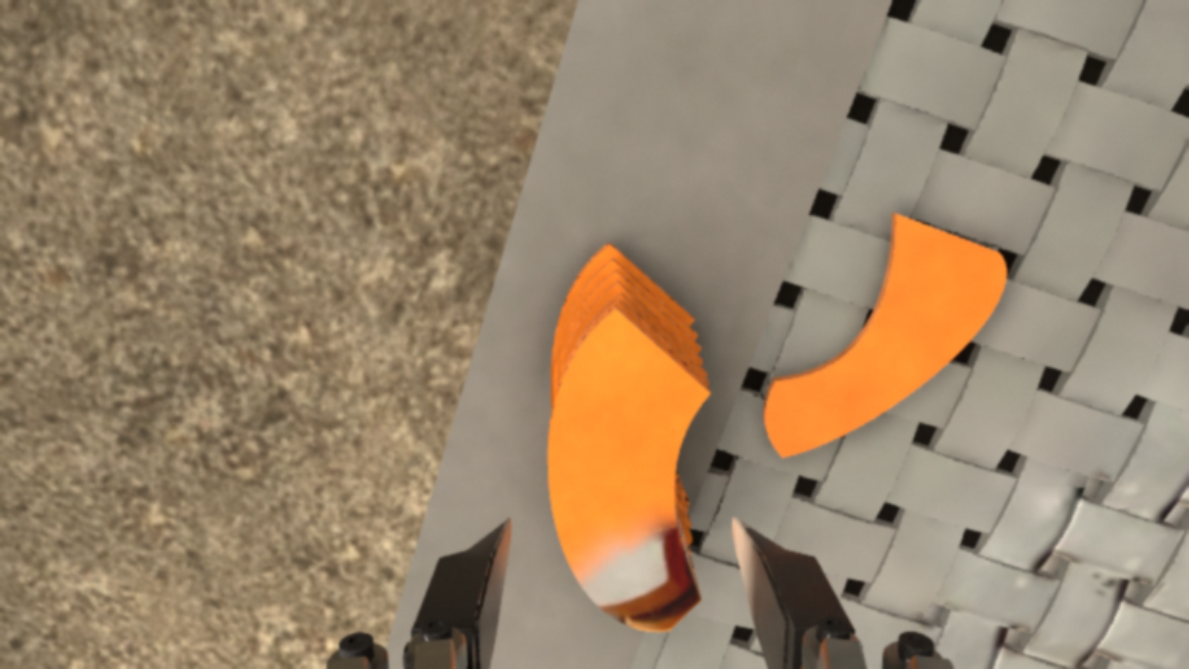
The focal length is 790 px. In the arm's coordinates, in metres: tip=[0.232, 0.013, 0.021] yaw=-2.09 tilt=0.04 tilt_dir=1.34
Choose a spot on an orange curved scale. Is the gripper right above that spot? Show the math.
Orange curved scale: pixel (627, 400)
Going straight down, the gripper lands at: (622, 457)
Error right in the picture ≈ 0.002 m
Error up in the picture ≈ 0.019 m
Picture right, in the arm's axes = (cos(yaw), sin(yaw)) = (cos(-2.09), sin(-2.09)) = (-0.496, -0.868)
Picture up, in the arm's axes = (-sin(yaw), cos(yaw)) = (0.868, -0.496)
Move = error right × picture right + error up × picture up = 0.002 × (-0.496, -0.868) + 0.019 × (0.868, -0.496) = (0.015, -0.011) m
Target = tip + move = (0.232, 0.013) + (0.015, -0.011) = (0.247, 0.002) m
Length of the move = √(0.015² + (-0.011)²) = 0.019 m
Lined up (within 0.02 m)? 0.019 < 0.02, so yes
